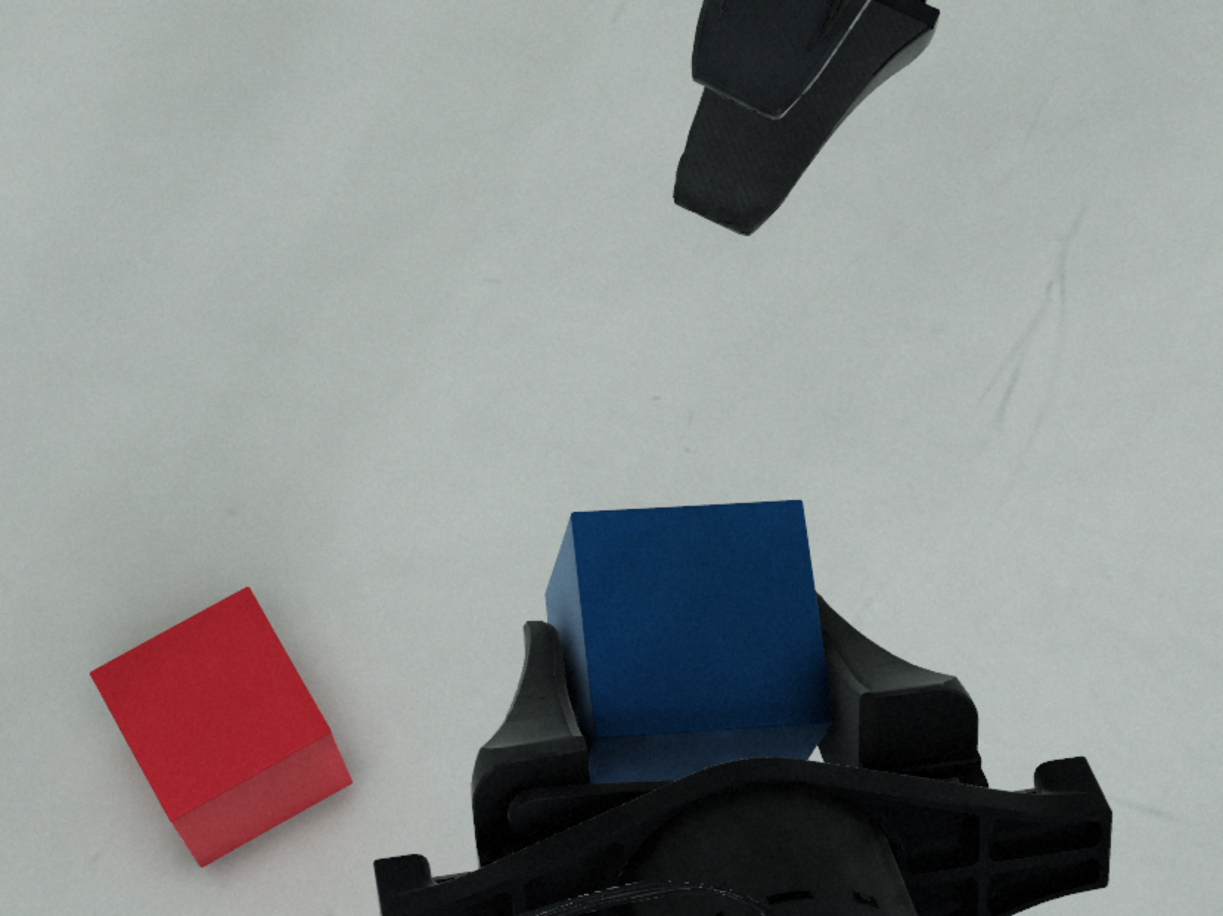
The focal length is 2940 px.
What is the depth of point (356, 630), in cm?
87.0
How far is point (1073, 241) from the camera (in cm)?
91.7
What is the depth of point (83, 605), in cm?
87.4
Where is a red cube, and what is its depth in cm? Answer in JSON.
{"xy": [214, 686], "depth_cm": 81.1}
